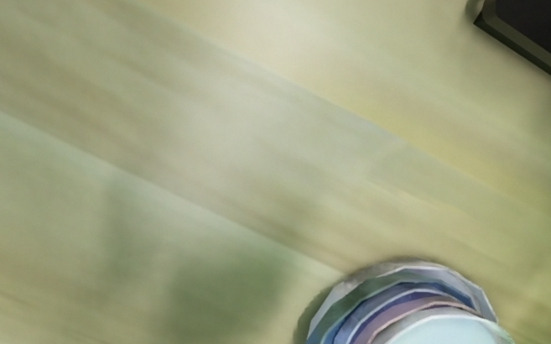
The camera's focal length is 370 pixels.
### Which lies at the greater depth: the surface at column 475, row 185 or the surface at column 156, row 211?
the surface at column 475, row 185

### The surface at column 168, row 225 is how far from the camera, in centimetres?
24.9 cm

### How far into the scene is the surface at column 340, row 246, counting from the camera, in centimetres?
27.7 cm

